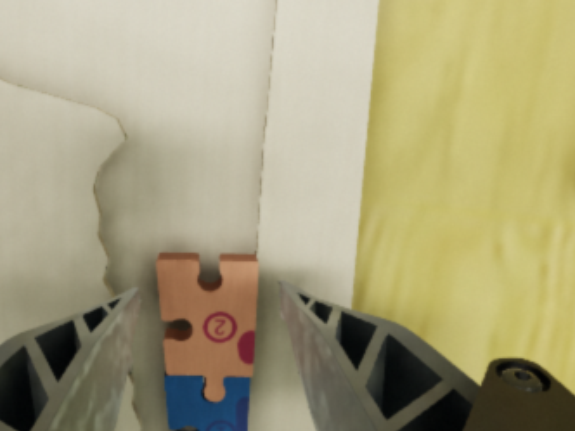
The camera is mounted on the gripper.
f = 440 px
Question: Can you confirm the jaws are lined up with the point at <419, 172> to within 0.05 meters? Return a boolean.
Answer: False

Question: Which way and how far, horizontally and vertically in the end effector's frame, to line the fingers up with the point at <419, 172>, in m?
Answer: right by 0.065, then up by 0.035

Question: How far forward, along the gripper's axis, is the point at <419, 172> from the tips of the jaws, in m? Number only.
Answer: 0.021

